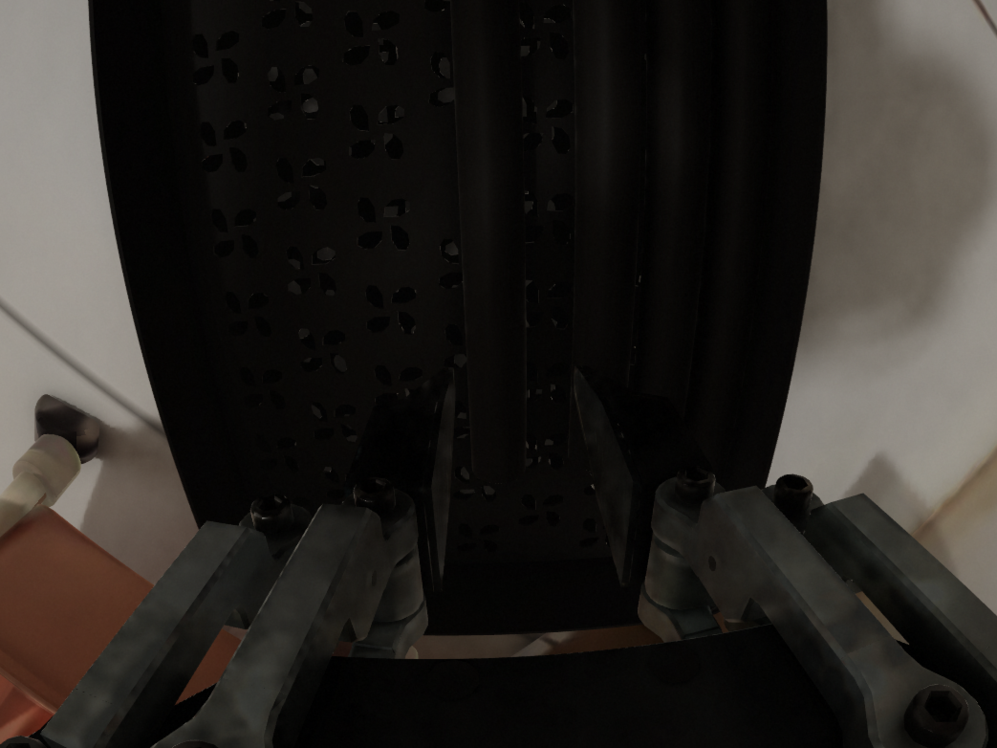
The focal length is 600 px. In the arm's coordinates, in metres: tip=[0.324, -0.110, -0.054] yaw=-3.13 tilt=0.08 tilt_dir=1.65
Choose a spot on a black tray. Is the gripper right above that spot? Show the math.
Black tray: pixel (195, 319)
Where the gripper would land: (507, 318)
Offset right in the image ≈ -0.105 m
Offset up in the image ≈ -0.003 m
Image right, in the arm's axes = (cos(yaw), sin(yaw)) = (cos(-3.13), sin(-3.13)) = (-1.000, -0.012)
Image up, in the arm's axes = (-sin(yaw), cos(yaw)) = (0.012, -1.000)
Move = offset right · image right + offset up · image up = -0.105 · (-1.000, -0.012) + (-0.003) · (0.012, -1.000) = (0.105, 0.004) m
Goal = tip + move = (0.324, -0.110) + (0.105, 0.004) = (0.429, -0.106) m
Distance to move = √(0.105² + 0.004²) = 0.105 m
Lined up (within 0.02 m)? 0.105 ≥ 0.02, so no
